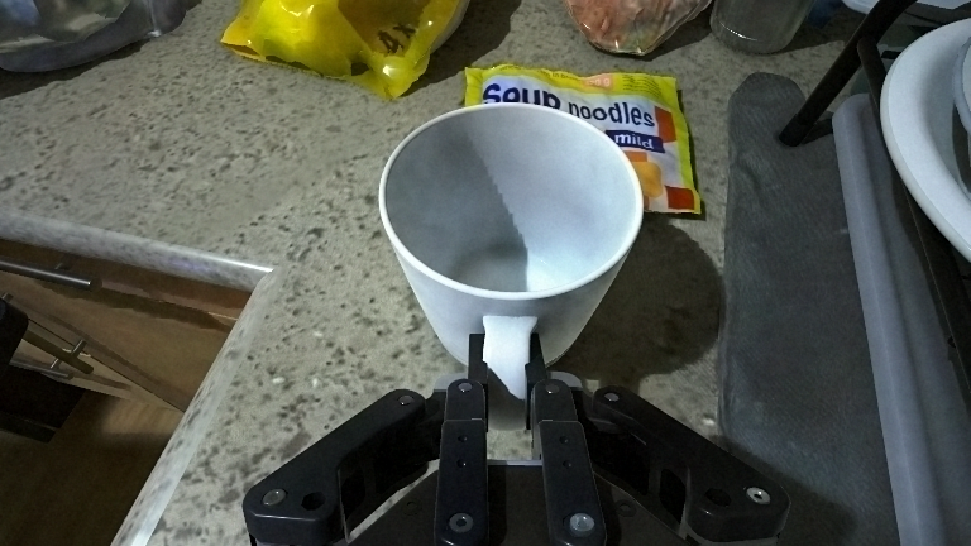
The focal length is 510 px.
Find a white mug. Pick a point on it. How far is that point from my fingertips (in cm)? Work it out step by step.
Where the fingertips would meet: at (504, 354), depth ≈ 21.0 cm
White mug: at (502, 200), depth ≈ 27.8 cm
Forward = object depth - fingertip depth = 27.8 - 21.0 = 6.8 cm
Right of the fingertips ≈ 0.2 cm
Down from the fingertips ≈ -7.3 cm
Total distance = sqrt(forward^2 + right^2 + down^2) = sqrt(6.8^2 + 0.2^2 + (-7.3)^2) = 10.0 cm
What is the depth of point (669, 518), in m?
0.14
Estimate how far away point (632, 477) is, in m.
0.16
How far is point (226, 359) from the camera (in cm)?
27.7
